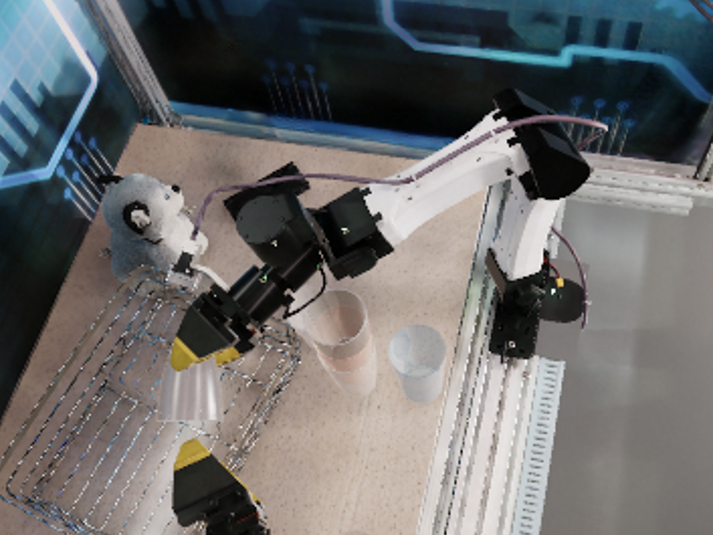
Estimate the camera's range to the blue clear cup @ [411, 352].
1.105 m.
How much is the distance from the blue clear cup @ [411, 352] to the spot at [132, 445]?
0.453 m.
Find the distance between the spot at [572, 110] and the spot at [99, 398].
0.908 m.
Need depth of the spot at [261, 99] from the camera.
1.438 m.
